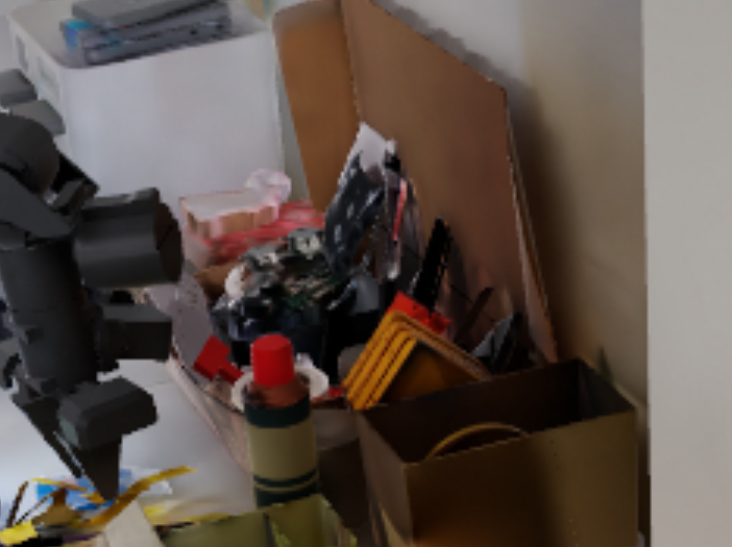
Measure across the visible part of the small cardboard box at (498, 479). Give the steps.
True size ≈ 20.1 cm
Edges: (369, 511), (637, 446)
Apparent size = √((637 - 369)² + (511 - 446)²) = 276 px
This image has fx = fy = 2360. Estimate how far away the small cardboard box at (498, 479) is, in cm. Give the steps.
Depth = focal length × true size / apparent size = 2360 × 20.1 / 276 = 171.9 cm
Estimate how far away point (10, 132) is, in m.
1.631
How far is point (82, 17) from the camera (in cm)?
210.6
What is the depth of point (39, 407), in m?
1.761
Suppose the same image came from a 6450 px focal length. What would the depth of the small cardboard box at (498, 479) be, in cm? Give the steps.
Depth = focal length × true size / apparent size = 6450 × 20.1 / 276 = 469.7 cm
